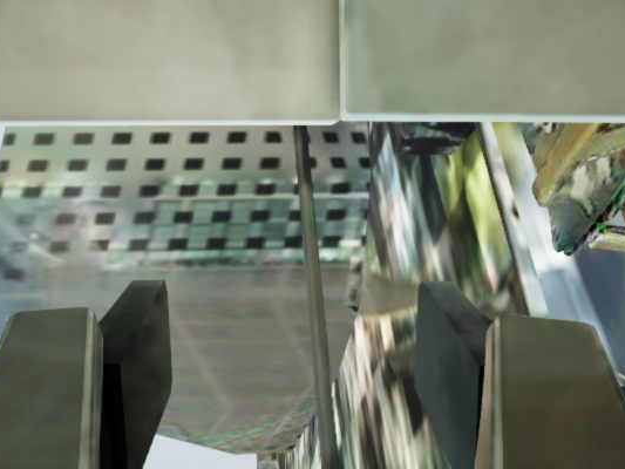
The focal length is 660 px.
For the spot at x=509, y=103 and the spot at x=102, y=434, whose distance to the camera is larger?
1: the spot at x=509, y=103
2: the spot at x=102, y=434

1

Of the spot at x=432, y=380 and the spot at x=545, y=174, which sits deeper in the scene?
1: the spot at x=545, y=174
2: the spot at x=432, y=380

1

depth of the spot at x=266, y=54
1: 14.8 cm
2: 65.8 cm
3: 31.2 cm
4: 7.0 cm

1

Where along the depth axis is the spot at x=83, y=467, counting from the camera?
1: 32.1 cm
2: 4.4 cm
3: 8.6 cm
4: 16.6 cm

2

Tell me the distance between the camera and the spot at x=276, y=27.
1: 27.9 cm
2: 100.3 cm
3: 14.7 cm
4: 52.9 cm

3

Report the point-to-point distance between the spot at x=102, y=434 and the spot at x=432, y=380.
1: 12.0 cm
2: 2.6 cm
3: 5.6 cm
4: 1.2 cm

3

